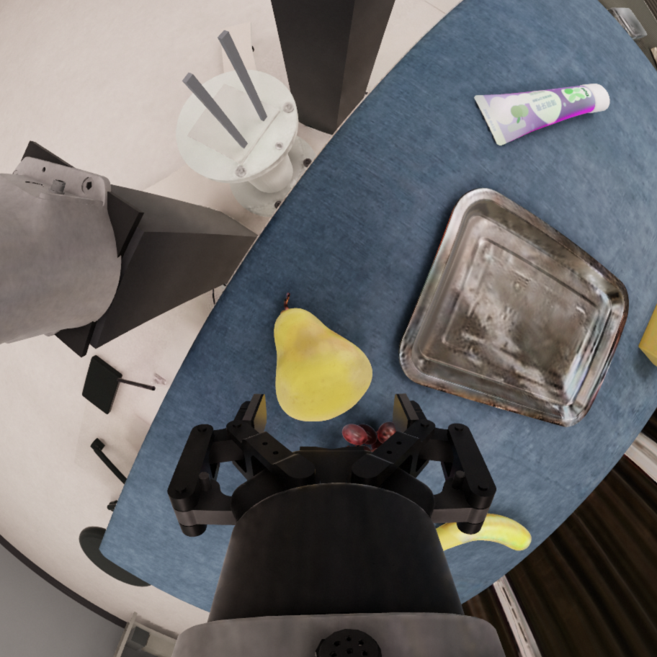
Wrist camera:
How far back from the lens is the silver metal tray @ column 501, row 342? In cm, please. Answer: Approximately 29.3 cm.
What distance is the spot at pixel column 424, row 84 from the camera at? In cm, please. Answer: Roughly 23.1 cm.
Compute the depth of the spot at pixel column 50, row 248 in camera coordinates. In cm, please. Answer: Estimated at 17.9 cm.
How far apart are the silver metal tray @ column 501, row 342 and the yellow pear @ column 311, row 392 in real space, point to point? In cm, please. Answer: Roughly 20.0 cm in a straight line.
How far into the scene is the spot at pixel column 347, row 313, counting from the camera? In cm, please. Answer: It's roughly 28.5 cm from the lens.
